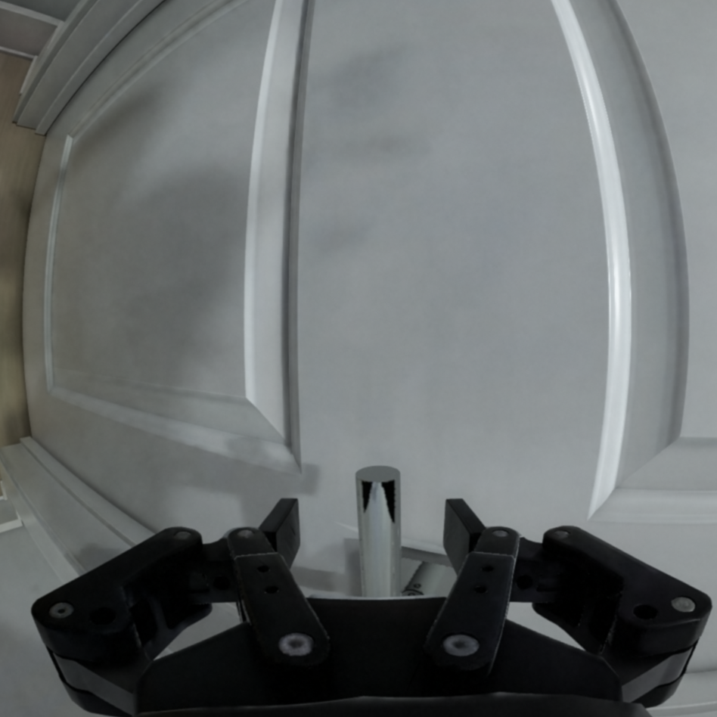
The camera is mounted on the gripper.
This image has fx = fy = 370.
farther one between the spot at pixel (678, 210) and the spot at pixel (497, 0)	the spot at pixel (497, 0)
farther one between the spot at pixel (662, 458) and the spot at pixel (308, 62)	the spot at pixel (308, 62)
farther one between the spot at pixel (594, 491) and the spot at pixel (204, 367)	the spot at pixel (204, 367)
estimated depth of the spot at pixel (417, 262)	19 cm
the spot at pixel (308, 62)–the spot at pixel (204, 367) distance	25 cm
